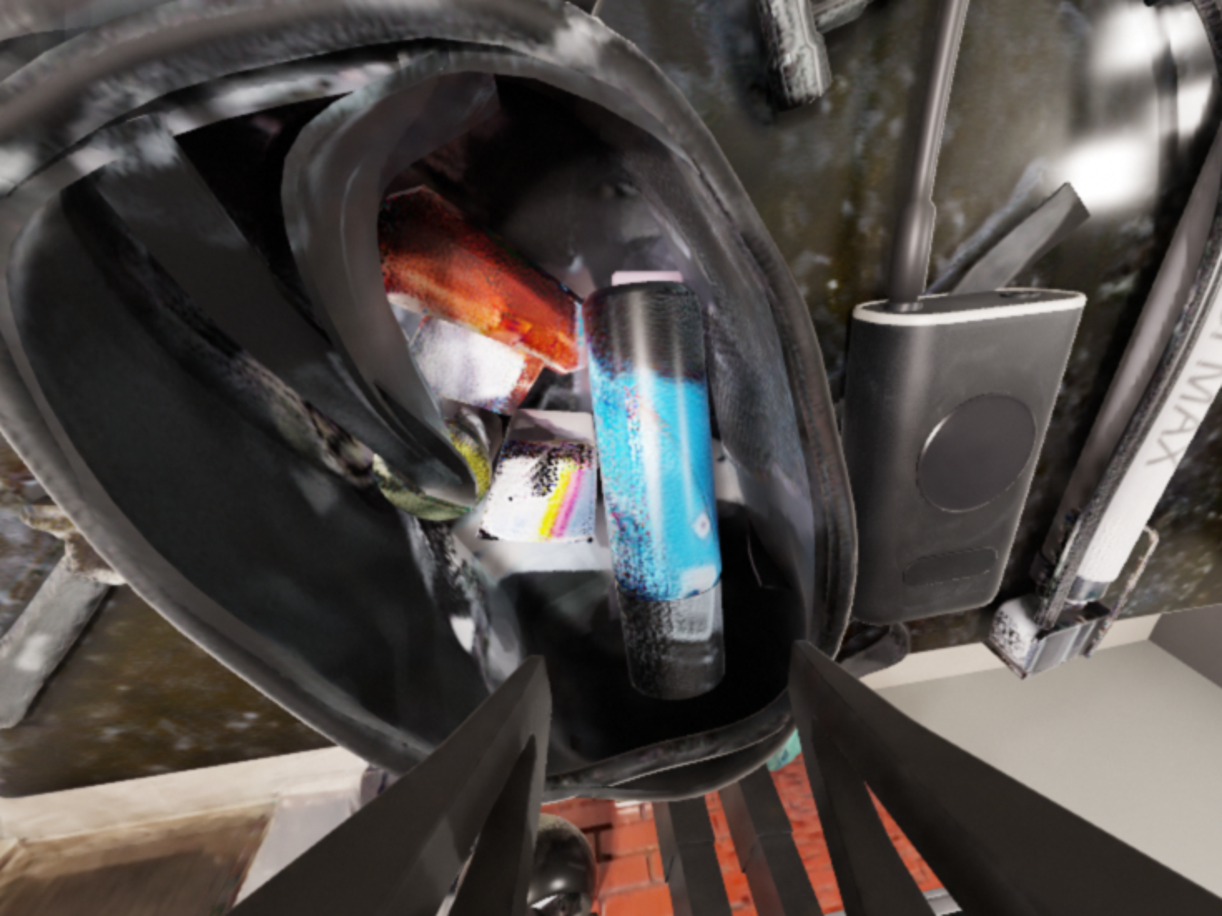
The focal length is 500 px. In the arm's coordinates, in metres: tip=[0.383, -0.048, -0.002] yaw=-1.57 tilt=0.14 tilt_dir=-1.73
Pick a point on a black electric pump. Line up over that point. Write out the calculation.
Black electric pump: pixel (946, 522)
Spot straight below the gripper: (640, 560)
Error right in the picture ≈ 0.129 m
Error up in the picture ≈ -0.024 m, after correcting for the viewing angle (in raw pixels, the point is above the landing spot)
Picture right, in the arm's axes = (cos(yaw), sin(yaw)) = (cos(-1.57), sin(-1.57)) = (0.001, -1.000)
Picture up, in the arm's axes = (-sin(yaw), cos(yaw)) = (1.000, 0.001)
Move = error right × picture right + error up × picture up = 0.129 × (0.001, -1.000) + (-0.024) × (1.000, 0.001) = (-0.024, -0.129) m
Target = tip + move = (0.383, -0.048) + (-0.024, -0.129) = (0.359, -0.177) m
Distance to move = √((-0.024)² + (-0.129)²) = 0.131 m
Lined up before the move (within 0.02 m)? 0.131 ≥ 0.02, so no
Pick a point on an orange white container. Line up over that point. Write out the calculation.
Orange white container: pixel (469, 359)
Spot straight below the gripper: (640, 560)
Error right in the picture ≈ -0.042 m
Error up in the picture ≈ 0.054 m
Picture right, in the arm's axes = (cos(yaw), sin(yaw)) = (cos(-1.57), sin(-1.57)) = (0.001, -1.000)
Picture up, in the arm's axes = (-sin(yaw), cos(yaw)) = (1.000, 0.001)
Move = error right × picture right + error up × picture up = -0.042 × (0.001, -1.000) + 0.054 × (1.000, 0.001) = (0.054, 0.042) m
Target = tip + move = (0.383, -0.048) + (0.054, 0.042) = (0.437, -0.006) m
Distance to move = √(0.054² + 0.042²) = 0.068 m
Lined up before the move (within 0.02 m)? 0.068 ≥ 0.02, so no
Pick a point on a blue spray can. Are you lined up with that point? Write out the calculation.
Blue spray can: pixel (664, 339)
Spot straight below the gripper: (640, 560)
Error right in the picture ≈ 0.012 m
Error up in the picture ≈ 0.059 m
Picture right, in the arm's axes = (cos(yaw), sin(yaw)) = (cos(-1.57), sin(-1.57)) = (0.001, -1.000)
Picture up, in the arm's axes = (-sin(yaw), cos(yaw)) = (1.000, 0.001)
Move = error right × picture right + error up × picture up = 0.012 × (0.001, -1.000) + 0.059 × (1.000, 0.001) = (0.059, -0.012) m
Target = tip + move = (0.383, -0.048) + (0.059, -0.012) = (0.442, -0.060) m
Distance to move = √(0.059² + (-0.012)²) = 0.060 m
Lined up (within 0.02 m)? 0.060 ≥ 0.02, so no
